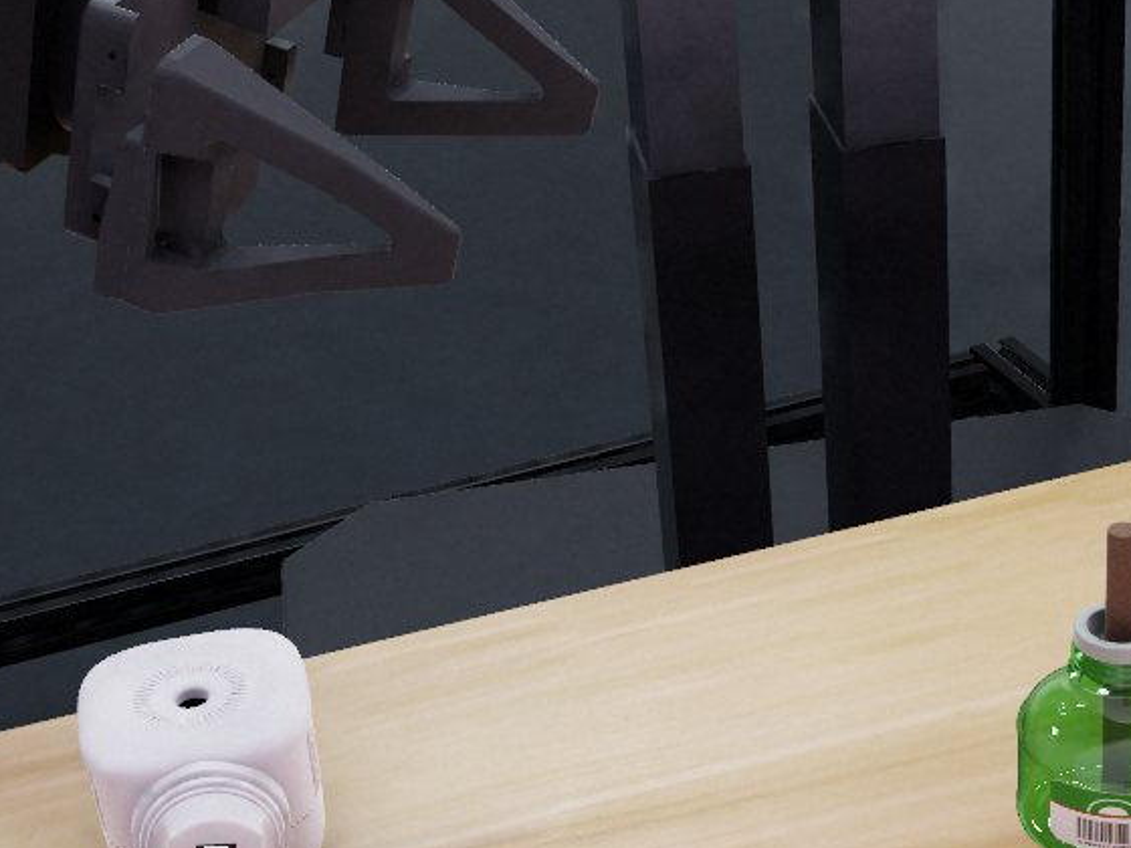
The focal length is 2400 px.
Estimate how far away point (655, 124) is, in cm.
115.1
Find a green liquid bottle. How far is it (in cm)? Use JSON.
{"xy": [1103, 776], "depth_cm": 55.3}
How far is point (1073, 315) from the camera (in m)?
1.761
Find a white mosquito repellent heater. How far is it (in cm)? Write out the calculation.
Location: (251, 818)
Opposite edges: (95, 804), (319, 767)
Size in the image = sqrt((319 - 95)**2 + (804 - 767)**2) = 227 px
Actual size ~ 5.6 cm
Depth = focal length * actual size / size in the image = 2400 * 5.6 / 227 = 59.2 cm
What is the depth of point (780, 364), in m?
2.244
